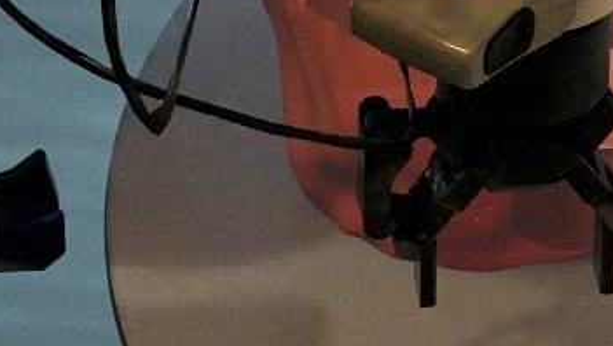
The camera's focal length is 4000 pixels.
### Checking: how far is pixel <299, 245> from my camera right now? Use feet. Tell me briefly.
Relative to the camera, pixel <299, 245> sits at a depth of 6.6 feet.

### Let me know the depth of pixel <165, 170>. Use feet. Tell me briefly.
In camera coordinates, pixel <165, 170> has a depth of 6.8 feet.

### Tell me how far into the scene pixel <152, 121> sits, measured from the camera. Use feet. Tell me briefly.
The depth of pixel <152, 121> is 5.2 feet.

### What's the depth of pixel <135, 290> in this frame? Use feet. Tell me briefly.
Pixel <135, 290> has a depth from the camera of 6.5 feet.

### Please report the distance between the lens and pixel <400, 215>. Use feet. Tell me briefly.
The distance between the lens and pixel <400, 215> is 5.8 feet.

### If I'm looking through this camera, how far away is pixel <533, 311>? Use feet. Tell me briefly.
Pixel <533, 311> sits 6.5 feet from the camera.

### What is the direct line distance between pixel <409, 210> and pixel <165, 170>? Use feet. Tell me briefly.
Pixel <409, 210> and pixel <165, 170> are 1.0 feet apart.

